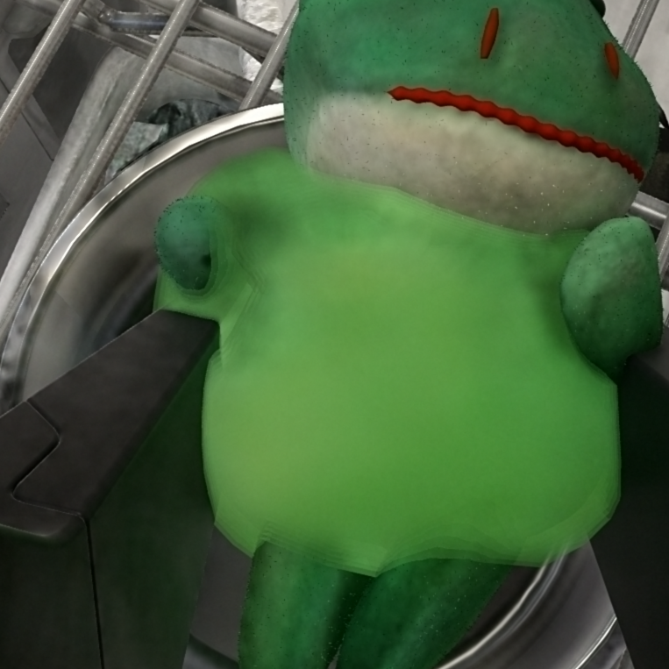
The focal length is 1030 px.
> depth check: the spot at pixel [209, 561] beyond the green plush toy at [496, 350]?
yes
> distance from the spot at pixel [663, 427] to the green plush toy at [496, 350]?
Close to 0.6 inches.
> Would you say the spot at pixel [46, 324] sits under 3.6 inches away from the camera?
no
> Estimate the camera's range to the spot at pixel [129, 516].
That's 2.8 inches.
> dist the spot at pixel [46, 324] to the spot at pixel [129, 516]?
Roughly 3.4 inches in a straight line.
